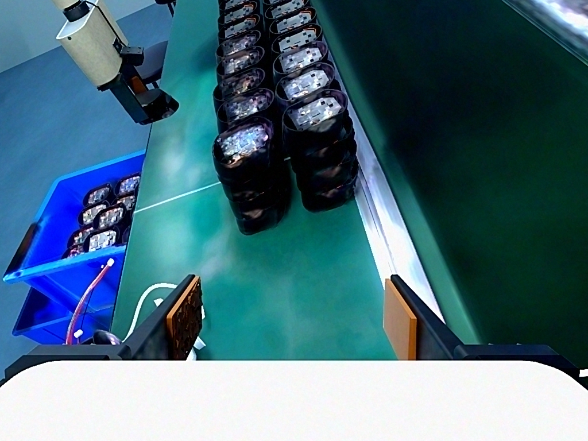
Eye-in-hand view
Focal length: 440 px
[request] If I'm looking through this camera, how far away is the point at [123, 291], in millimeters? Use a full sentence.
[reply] Along the camera's viewing axis, the point at [123, 291] is 620 mm out.
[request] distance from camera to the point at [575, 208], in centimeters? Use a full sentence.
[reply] The depth of the point at [575, 208] is 46.6 cm.
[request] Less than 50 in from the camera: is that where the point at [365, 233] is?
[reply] Yes
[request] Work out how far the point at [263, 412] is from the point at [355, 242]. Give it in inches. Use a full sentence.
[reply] The 3D distance between the point at [263, 412] and the point at [355, 242] comes to 18.0 in.
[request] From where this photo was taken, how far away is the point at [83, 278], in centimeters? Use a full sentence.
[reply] From the lens, the point at [83, 278] is about 94.2 cm away.
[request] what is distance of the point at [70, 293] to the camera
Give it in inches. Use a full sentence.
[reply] Along the camera's viewing axis, the point at [70, 293] is 38.7 in out.
